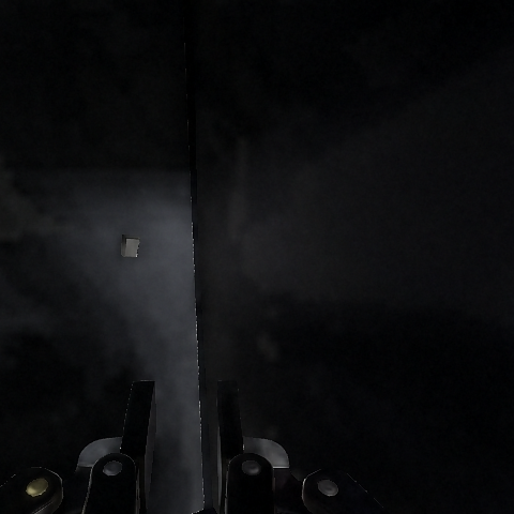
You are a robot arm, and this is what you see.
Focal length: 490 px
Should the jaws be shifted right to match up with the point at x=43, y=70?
No
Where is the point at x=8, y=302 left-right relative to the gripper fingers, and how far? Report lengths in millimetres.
Should be 98 millimetres to the left.
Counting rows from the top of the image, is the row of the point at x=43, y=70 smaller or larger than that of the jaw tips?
The row number is smaller for the point at x=43, y=70.
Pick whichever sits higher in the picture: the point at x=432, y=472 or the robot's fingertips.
In the picture, the robot's fingertips appear higher than the point at x=432, y=472.
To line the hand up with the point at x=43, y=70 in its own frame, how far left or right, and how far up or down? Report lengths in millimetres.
You'd move 72 millimetres to the left and 111 millimetres up.
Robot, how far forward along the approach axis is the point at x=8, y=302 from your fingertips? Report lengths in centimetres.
Approx. 9.5 centimetres.
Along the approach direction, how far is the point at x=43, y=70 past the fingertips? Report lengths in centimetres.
Approximately 11.3 centimetres.
